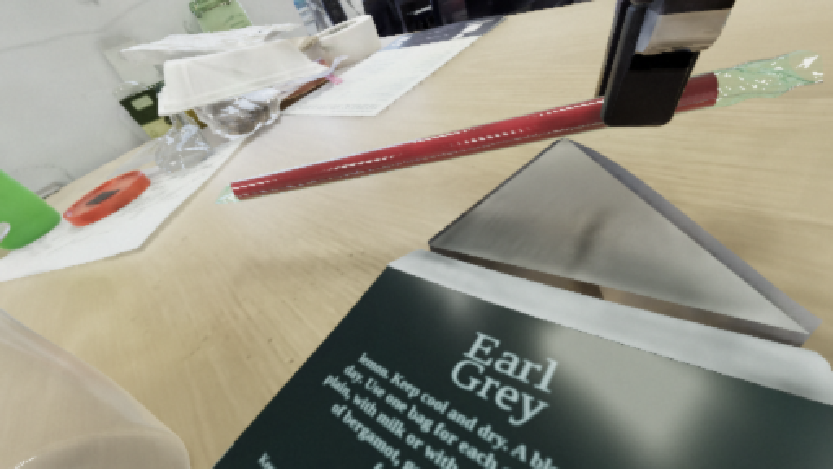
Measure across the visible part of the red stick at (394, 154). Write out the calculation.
Actual size ~ 19.0 cm
Edges: (221, 189), (600, 113)
Size in pixels = sqrt((600 - 221)**2 + (189 - 113)**2) = 387 px
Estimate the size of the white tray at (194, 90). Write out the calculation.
Actual size ~ 18.2 cm
Edges: (163, 89), (300, 51)
Size in pixels = sqrt((300 - 163)**2 + (89 - 51)**2) = 142 px
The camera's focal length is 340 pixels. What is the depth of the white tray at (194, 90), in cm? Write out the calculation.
Depth = focal length * actual size / size in pixels = 340 * 18.2 / 142 = 43.6 cm
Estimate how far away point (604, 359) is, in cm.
4.9
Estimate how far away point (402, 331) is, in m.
0.06
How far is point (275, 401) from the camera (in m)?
0.06
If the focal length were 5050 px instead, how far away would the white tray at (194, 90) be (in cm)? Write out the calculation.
Depth = focal length * actual size / size in pixels = 5050 * 18.2 / 142 = 647.3 cm
